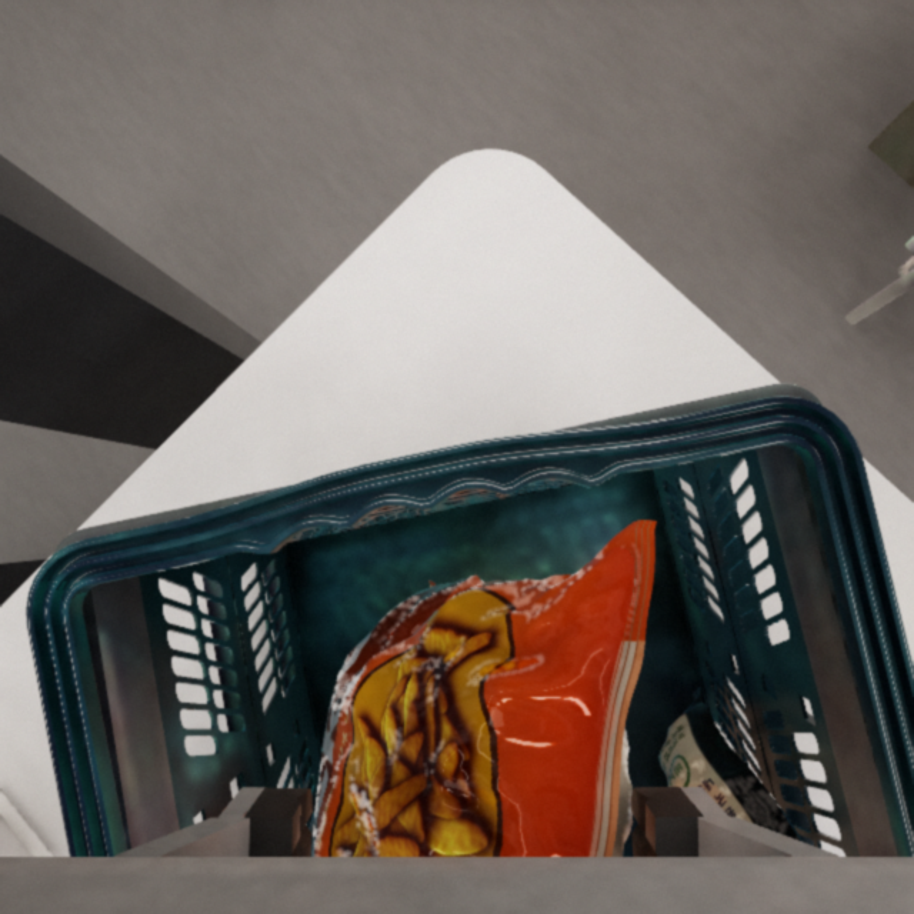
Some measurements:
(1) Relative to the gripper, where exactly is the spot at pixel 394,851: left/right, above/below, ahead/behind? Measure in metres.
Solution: Left 0.018m, then down 0.011m, then forward 0.009m
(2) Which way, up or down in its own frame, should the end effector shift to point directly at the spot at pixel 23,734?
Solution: Down
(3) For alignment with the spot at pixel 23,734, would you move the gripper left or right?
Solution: Left
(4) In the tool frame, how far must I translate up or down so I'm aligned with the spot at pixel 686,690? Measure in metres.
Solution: Down 0.014m
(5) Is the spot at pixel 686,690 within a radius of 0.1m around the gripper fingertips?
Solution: Nope
